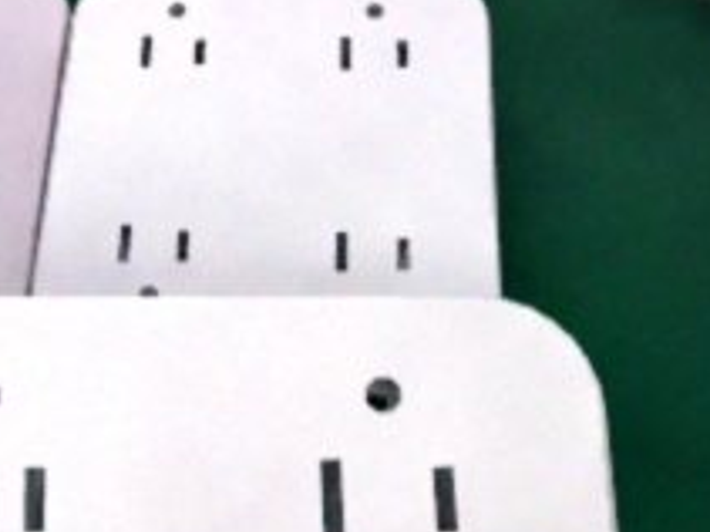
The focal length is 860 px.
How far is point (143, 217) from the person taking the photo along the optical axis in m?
0.177

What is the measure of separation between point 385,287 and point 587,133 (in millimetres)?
76

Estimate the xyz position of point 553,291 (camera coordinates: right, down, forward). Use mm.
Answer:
(42, 6, 207)

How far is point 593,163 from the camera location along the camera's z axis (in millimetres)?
221

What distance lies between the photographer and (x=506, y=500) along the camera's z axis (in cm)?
9.8

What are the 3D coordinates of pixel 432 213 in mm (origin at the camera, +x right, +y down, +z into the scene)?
(14, -10, 184)

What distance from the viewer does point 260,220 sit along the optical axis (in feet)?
0.588

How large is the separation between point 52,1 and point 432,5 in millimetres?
87

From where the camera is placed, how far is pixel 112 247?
0.173m

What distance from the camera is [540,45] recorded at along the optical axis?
0.233 meters

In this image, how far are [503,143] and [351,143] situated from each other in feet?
0.157

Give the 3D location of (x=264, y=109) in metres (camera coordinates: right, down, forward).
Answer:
(-0.021, -0.034, 0.189)

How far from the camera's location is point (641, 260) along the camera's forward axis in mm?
212

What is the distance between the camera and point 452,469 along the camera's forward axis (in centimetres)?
9.8

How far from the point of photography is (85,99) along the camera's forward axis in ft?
0.611
